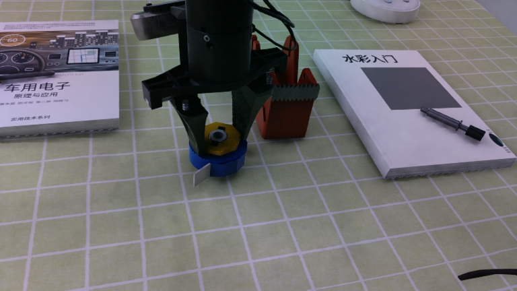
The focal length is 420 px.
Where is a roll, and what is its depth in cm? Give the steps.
Pixel: (204, 168)
Opposite edges: (191, 164), (244, 161)
Span in pixels = sqrt((244 - 191)**2 + (164 - 161)**2) = 53 px
Actual span ~ 5.6 cm
Distance from the camera = focal length * actual span / span in pixels = 420 * 5.6 / 53 = 44.4 cm
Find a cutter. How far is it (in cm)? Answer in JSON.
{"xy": [287, 95], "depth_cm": 46.9}
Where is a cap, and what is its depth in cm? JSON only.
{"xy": [229, 145], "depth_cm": 44.1}
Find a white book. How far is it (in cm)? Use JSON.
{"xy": [394, 108], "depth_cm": 57.1}
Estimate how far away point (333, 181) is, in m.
0.477
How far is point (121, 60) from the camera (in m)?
0.603
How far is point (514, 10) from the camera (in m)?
0.945
